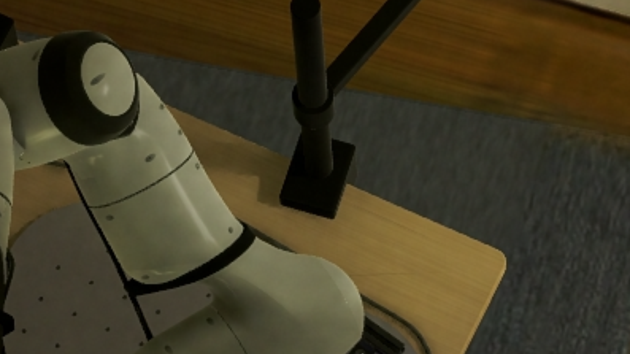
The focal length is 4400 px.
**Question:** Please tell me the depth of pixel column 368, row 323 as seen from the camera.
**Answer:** That's 4.47 meters.

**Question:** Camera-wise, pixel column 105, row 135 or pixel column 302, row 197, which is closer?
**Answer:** Pixel column 105, row 135.

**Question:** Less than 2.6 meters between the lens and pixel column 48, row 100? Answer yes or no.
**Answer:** No.

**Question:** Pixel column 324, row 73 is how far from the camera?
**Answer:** Maybe 4.30 meters.

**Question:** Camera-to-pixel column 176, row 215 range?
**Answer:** Maybe 4.03 meters.

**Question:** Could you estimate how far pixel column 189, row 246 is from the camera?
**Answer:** Around 4.04 meters.

